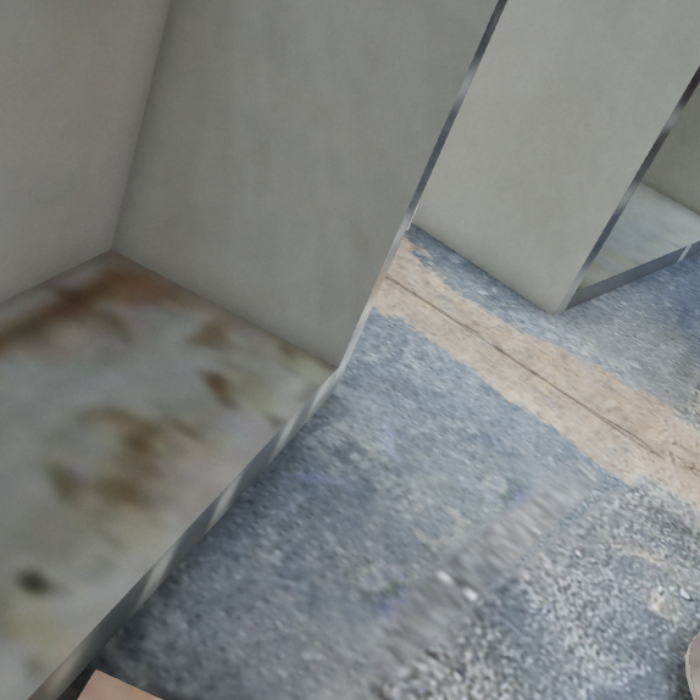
Query: What depth does the camera see point column 584, row 214 at?
Result: 624 mm
Query: So how far away from us is point column 492, row 172 in this picture?
Result: 661 mm
Query: Looking at this photo, what's the depth of point column 100, row 510?
Result: 308 mm
Query: Distance of point column 293, row 221 from the lens?
Result: 421 mm
Query: Distance of point column 492, row 172 relative to point column 6, row 281?
Result: 393 mm
Query: Using depth, how far is point column 405, row 150 from point column 100, row 510?
Result: 203 mm
Query: the depth at point column 6, row 281?
Result: 388 mm
Query: Depth of point column 228, row 277 from the viewer?
Result: 446 mm
